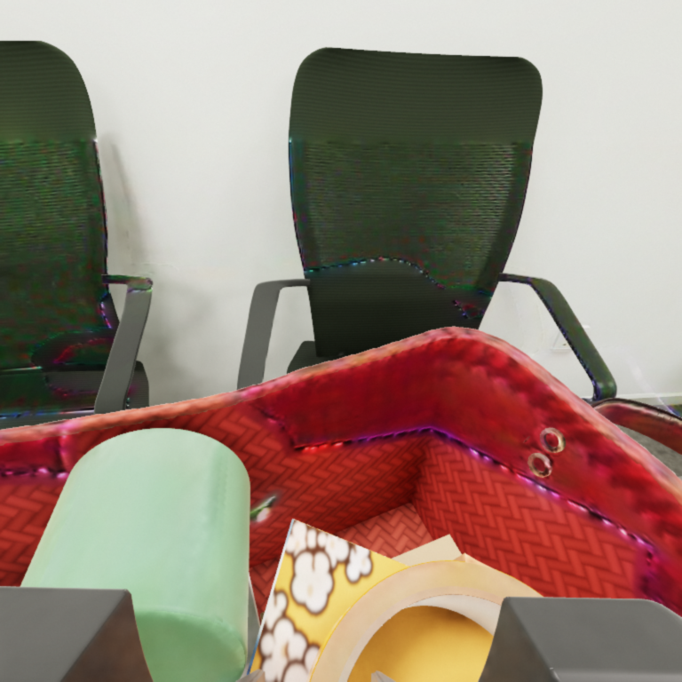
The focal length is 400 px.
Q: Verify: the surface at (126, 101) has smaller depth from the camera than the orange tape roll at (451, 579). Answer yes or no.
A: no
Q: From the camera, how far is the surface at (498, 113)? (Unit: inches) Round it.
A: approx. 27in
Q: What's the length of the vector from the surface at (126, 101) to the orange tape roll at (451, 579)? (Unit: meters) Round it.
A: approx. 0.84m
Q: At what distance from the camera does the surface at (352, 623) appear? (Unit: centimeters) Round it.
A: approx. 12cm
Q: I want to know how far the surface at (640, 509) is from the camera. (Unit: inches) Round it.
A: approx. 7in
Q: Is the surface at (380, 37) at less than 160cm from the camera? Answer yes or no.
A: yes
